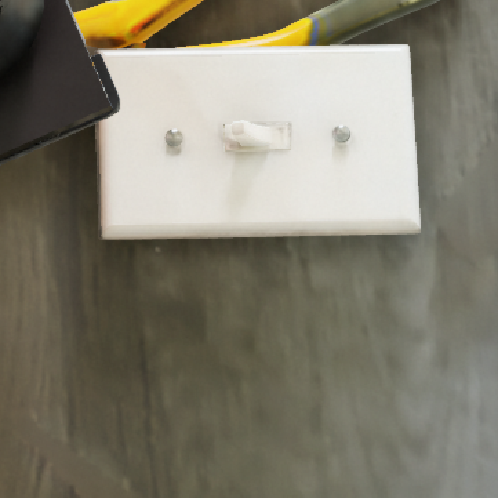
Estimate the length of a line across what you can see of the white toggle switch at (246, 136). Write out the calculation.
Physical size ≈ 2.4 cm
Opposite edges: (223, 136), (289, 136)
Apparent size = 289 − 223 = 66 px
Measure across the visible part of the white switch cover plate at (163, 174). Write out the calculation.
Physical size ≈ 11.5 cm
Opposite edges: (96, 144), (415, 138)
Apparent size = √((415 − 96)² + (144 − 138)²) = 319 px
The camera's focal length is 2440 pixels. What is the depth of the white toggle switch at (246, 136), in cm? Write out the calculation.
Depth = focal length × physical size / apparent size = 2440 × 2.4 / 66 = 88.7 cm
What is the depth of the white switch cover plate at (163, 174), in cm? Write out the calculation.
Depth = focal length × physical size / apparent size = 2440 × 11.5 / 319 = 88.0 cm
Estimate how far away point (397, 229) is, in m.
0.873
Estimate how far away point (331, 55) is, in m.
0.887
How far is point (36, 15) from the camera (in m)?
0.760
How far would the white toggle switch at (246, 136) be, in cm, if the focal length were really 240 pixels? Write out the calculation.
Depth = focal length × physical size / apparent size = 240 × 2.4 / 66 = 8.7 cm
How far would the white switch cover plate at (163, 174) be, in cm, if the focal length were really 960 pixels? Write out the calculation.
Depth = focal length × physical size / apparent size = 960 × 11.5 / 319 = 34.6 cm
